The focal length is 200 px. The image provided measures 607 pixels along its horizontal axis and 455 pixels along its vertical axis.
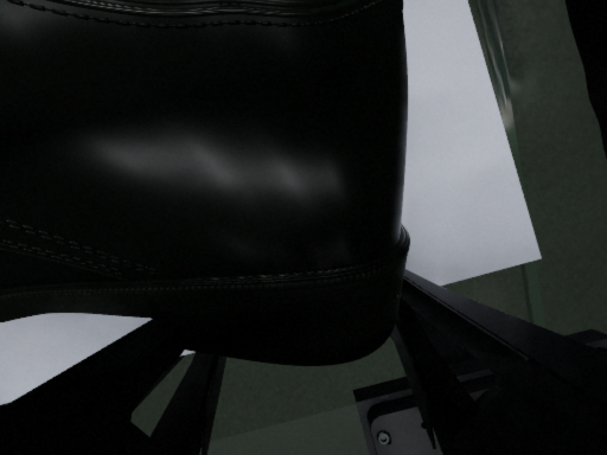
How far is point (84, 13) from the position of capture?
0.03 meters

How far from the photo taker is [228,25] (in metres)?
0.03

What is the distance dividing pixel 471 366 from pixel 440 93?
9.17 inches

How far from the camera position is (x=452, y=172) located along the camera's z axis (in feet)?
0.57

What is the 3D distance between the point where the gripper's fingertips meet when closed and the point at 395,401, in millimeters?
145

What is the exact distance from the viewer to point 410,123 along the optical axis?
0.567 ft

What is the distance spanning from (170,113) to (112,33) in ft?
0.04

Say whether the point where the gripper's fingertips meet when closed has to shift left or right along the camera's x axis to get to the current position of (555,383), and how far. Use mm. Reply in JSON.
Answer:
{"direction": "right", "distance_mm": 43}

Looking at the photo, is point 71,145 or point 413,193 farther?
point 413,193

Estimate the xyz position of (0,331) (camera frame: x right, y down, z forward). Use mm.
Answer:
(-269, 92, 176)

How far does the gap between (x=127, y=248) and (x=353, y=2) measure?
0.07 meters

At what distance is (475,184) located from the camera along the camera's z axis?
172 mm

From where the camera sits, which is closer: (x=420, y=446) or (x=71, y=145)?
(x=71, y=145)

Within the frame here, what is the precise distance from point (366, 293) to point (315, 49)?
0.05m

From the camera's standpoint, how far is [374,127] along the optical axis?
0.144 feet

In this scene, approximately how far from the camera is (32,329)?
0.17 metres

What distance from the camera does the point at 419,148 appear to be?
0.567ft

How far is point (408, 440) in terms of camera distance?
0.15m

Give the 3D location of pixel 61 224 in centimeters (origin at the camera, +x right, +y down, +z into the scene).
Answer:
(-5.0, -0.1, 4.1)

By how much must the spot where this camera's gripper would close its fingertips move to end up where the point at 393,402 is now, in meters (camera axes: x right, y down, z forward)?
(0.069, 0.113, 0.058)

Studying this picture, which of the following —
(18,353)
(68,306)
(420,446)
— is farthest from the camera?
(18,353)

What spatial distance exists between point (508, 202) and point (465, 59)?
0.13 m

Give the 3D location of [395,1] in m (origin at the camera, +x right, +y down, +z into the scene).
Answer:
(0.021, -0.052, 0.045)

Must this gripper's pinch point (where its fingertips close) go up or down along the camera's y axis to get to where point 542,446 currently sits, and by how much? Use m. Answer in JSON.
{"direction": "down", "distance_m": 0.017}

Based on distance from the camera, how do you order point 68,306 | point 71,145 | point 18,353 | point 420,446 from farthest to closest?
point 18,353 → point 420,446 → point 68,306 → point 71,145

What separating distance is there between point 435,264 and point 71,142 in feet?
0.70

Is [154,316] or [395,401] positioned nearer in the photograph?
[154,316]
